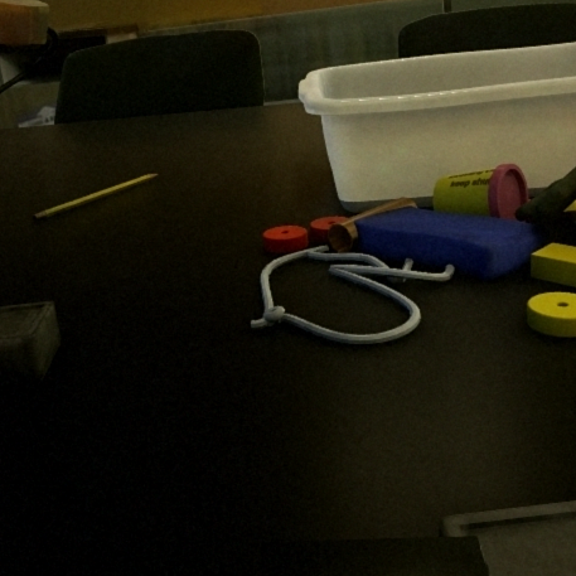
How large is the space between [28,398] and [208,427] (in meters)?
0.103

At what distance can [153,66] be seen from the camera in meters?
1.368

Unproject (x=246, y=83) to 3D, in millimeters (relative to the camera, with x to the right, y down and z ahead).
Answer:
(-81, -401, 1365)

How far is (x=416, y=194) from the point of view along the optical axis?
0.596m

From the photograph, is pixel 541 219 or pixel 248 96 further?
pixel 248 96

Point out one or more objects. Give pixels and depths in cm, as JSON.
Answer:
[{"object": "white cord", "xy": [276, 316], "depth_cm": 40.7}, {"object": "yellow disc", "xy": [547, 320], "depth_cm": 37.2}, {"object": "small yellow block", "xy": [546, 266], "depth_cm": 43.7}, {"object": "blue block", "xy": [484, 256], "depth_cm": 44.0}]

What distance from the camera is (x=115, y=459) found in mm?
305

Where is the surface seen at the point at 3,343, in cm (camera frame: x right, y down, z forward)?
(-14.5, 2.8, 35.9)

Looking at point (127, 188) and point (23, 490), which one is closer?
point (23, 490)

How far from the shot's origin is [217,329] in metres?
0.418

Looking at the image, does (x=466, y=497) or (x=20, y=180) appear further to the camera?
(x=20, y=180)

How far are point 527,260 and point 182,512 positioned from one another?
287mm

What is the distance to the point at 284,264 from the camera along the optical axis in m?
0.511

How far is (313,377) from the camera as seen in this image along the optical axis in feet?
1.170

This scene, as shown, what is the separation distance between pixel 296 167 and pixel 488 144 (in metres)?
0.281

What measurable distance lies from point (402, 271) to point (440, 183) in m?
0.126

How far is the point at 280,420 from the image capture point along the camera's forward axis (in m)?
0.323

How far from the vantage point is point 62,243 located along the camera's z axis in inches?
23.90
